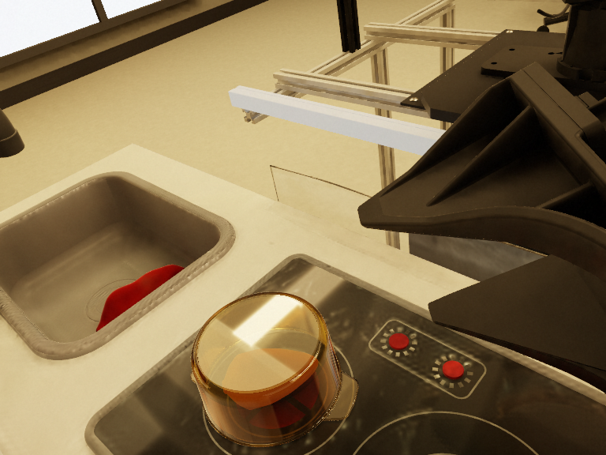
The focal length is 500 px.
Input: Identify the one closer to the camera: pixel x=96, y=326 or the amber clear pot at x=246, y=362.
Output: The amber clear pot at x=246, y=362.
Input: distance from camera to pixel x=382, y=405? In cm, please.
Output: 27.9 centimeters.
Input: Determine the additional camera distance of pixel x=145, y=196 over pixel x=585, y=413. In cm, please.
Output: 27.2 centimeters.
